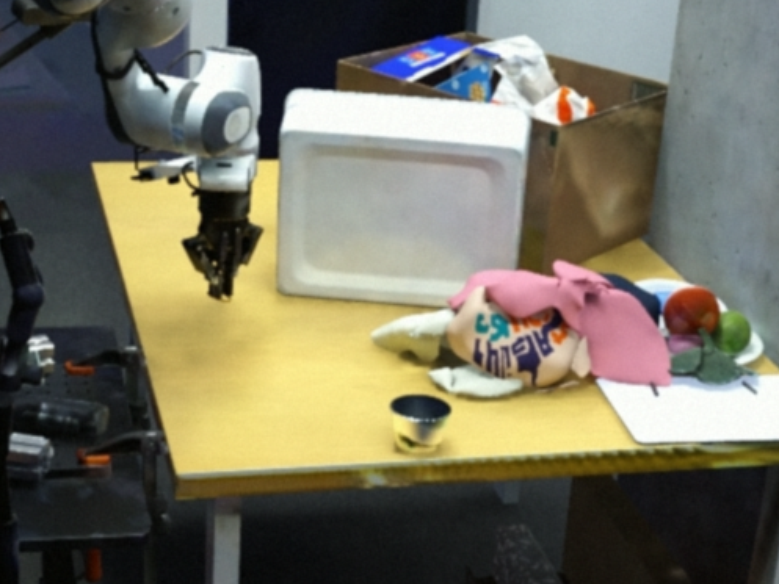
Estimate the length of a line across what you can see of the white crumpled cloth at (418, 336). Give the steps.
True size ~ 6.6 cm
Edges: (414, 314), (423, 360)
Size in pixels = sqrt((423 - 414)**2 + (360 - 314)**2) = 47 px
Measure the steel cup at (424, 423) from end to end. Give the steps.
True size ~ 7.0 cm
Edges: (391, 423), (446, 423)
Size in pixels = 446 - 391 = 55 px
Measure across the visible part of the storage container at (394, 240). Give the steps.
True size ~ 36.7 cm
Edges: (277, 190), (521, 211)
Size in pixels = sqrt((521 - 277)**2 + (211 - 190)**2) = 245 px
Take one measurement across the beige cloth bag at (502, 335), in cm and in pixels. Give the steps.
True size ~ 20.3 cm
Edges: (451, 321), (590, 361)
Size in pixels = sqrt((590 - 451)**2 + (361 - 321)**2) = 145 px
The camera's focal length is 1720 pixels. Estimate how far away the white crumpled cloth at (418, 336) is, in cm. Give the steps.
Distance = focal length * true size / size in pixels = 1720 * 6.6 / 47 = 241.5 cm
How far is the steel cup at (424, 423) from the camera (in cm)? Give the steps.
Distance = focal length * true size / size in pixels = 1720 * 7.0 / 55 = 218.9 cm
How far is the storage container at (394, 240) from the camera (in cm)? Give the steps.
Distance = focal length * true size / size in pixels = 1720 * 36.7 / 245 = 257.6 cm
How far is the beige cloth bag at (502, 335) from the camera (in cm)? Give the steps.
Distance = focal length * true size / size in pixels = 1720 * 20.3 / 145 = 240.8 cm
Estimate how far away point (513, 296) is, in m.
2.344
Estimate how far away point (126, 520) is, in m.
1.985
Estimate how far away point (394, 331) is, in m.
2.457
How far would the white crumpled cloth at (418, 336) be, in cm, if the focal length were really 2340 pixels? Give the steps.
Distance = focal length * true size / size in pixels = 2340 * 6.6 / 47 = 328.6 cm
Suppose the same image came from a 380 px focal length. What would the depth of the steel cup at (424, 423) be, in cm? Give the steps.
Distance = focal length * true size / size in pixels = 380 * 7.0 / 55 = 48.4 cm
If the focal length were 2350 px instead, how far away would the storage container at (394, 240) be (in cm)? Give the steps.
Distance = focal length * true size / size in pixels = 2350 * 36.7 / 245 = 352.0 cm
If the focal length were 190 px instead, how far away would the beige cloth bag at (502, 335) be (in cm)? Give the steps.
Distance = focal length * true size / size in pixels = 190 * 20.3 / 145 = 26.6 cm
